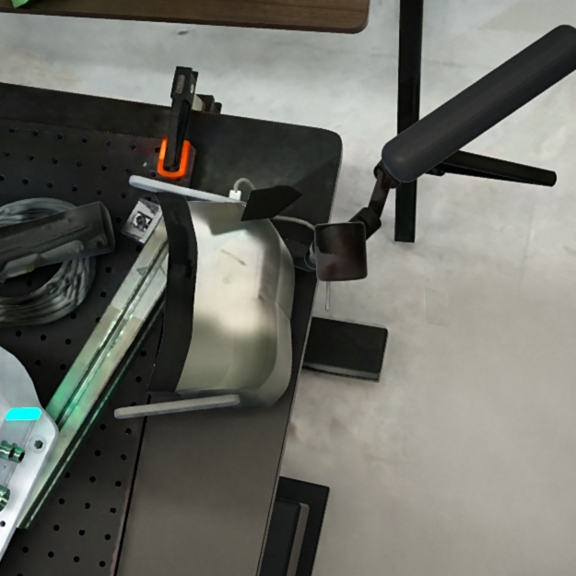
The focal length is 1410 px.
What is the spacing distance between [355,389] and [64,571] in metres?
0.863

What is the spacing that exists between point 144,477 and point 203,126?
0.350 meters

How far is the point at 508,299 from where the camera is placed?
2.113 m

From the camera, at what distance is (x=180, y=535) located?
4.342ft

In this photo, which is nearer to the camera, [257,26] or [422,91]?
[257,26]

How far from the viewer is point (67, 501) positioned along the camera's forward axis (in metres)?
1.331

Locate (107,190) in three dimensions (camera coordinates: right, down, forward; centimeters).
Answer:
(-17.8, -9.6, 138.9)

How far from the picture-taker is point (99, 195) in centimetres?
138.8

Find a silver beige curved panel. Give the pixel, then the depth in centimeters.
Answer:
(222, 329), 120.2 centimeters

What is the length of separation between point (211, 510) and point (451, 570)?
81.4 centimetres

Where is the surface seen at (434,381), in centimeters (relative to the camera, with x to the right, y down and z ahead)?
(21.8, 13.9, 210.4)

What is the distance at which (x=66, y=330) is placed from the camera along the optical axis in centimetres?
136.5

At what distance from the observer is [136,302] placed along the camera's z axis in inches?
52.49

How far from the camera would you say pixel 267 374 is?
121.8cm

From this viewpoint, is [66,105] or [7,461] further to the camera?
[66,105]

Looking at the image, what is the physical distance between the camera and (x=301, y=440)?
211.1 cm

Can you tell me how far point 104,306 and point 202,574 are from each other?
27.2 cm

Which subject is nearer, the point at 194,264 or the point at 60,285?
the point at 194,264
